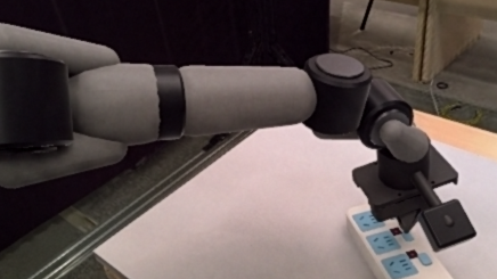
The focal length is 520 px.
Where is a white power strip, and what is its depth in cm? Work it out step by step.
Location: (389, 256)
Opposite edges: (375, 275), (426, 243)
Span in the image = √((426 − 375)² + (275 − 243)²) = 60 px
Real span ≈ 7.5 cm
Distance = focal length × real span / span in the image = 520 × 7.5 / 60 = 65.0 cm
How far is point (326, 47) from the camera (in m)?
2.093
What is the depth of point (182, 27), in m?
1.984
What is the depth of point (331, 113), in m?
0.475
